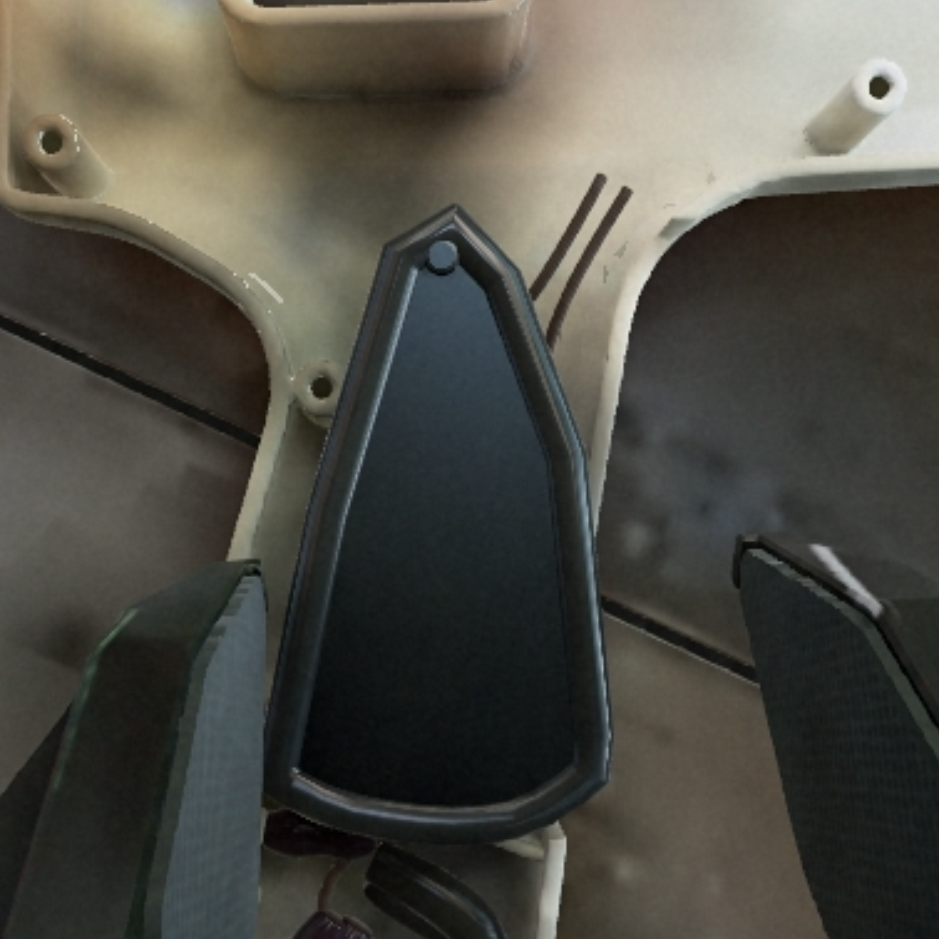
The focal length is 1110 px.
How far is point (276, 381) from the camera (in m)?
0.111
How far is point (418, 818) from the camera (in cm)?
10.9
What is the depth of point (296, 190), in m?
0.122
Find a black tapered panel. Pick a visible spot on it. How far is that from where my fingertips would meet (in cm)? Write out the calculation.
Where the fingertips would meet: at (506, 576), depth ≈ 11.0 cm
Black tapered panel: at (480, 709), depth ≈ 10.9 cm
Forward = object depth − fingertip depth = 10.9 − 11.0 = -0.1 cm
Right of the fingertips ≈ -0.3 cm
Down from the fingertips ≈ 1.3 cm
Distance = √(forward² + right² + down²) = √((-0.1)² + (-0.3)² + 1.3²) = 1.3 cm
